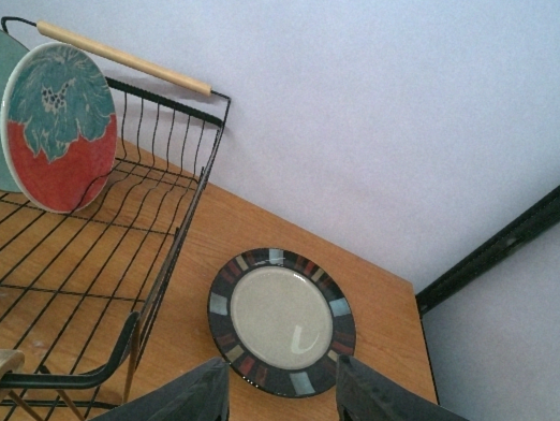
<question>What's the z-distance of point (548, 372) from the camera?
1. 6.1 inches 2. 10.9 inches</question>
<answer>2</answer>
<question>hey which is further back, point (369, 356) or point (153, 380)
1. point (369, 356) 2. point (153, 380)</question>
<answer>1</answer>
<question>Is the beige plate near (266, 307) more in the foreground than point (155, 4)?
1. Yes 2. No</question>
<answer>1</answer>
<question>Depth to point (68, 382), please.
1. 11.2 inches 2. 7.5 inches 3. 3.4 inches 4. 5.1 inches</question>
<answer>3</answer>
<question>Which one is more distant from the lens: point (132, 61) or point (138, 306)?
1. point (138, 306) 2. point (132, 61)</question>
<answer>2</answer>
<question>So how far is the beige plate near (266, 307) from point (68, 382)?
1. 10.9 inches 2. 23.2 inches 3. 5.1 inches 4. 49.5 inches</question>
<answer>1</answer>
